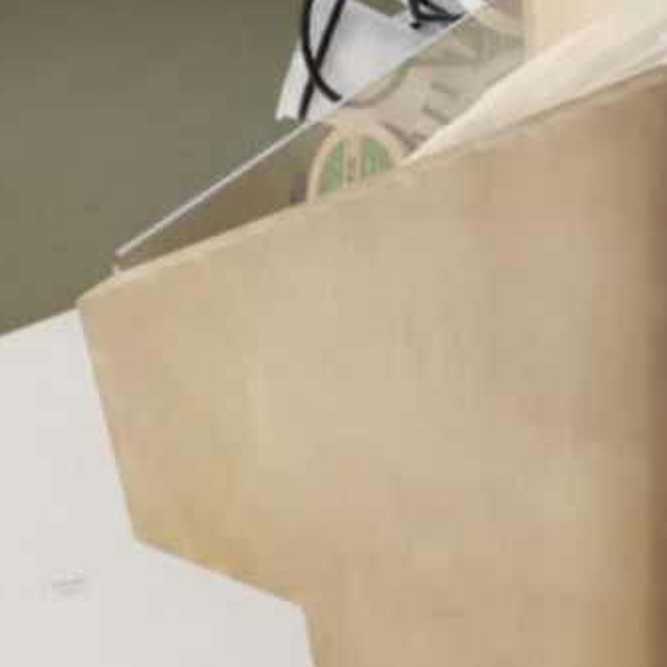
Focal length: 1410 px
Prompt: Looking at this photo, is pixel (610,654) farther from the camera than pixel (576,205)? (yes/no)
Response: Yes

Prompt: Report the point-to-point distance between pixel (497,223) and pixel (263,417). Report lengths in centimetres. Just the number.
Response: 6.3

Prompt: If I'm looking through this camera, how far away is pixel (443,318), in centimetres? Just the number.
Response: 19.2

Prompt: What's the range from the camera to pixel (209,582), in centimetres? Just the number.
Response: 64.8

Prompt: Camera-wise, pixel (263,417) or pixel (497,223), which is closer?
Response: pixel (497,223)

